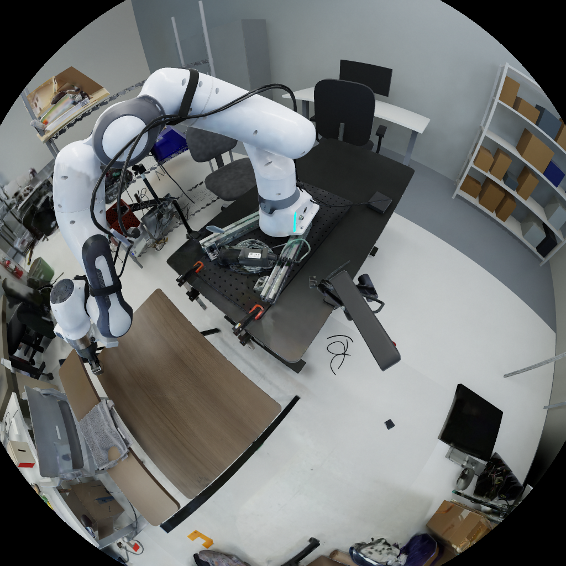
Of the two, pixel (x=233, y=117) and pixel (x=257, y=482), the one nearest the camera is pixel (x=233, y=117).
In camera coordinates, the grey towel seen at (x=106, y=424) has a depth of 39.1 cm.
Between pixel (x=310, y=152) and pixel (x=104, y=197), the greater distance from the camera belongs to pixel (x=310, y=152).
